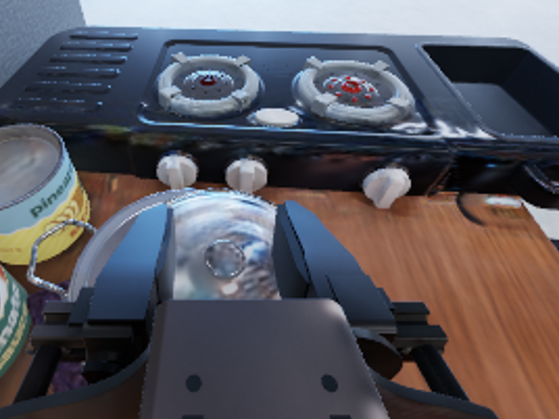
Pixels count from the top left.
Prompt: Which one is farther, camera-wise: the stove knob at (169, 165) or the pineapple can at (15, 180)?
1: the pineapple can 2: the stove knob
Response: 2

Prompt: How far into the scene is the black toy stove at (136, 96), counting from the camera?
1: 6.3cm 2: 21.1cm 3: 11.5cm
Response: 2

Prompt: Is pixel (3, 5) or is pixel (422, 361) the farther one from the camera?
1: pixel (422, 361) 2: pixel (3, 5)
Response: 2

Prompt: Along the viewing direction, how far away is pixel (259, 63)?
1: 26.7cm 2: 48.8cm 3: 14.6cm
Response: 1

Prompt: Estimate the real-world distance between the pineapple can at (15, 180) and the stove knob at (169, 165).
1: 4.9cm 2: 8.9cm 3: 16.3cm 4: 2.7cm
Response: 2

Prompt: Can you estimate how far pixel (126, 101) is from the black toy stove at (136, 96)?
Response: 0.9cm

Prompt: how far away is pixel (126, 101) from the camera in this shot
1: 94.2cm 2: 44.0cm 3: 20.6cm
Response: 3

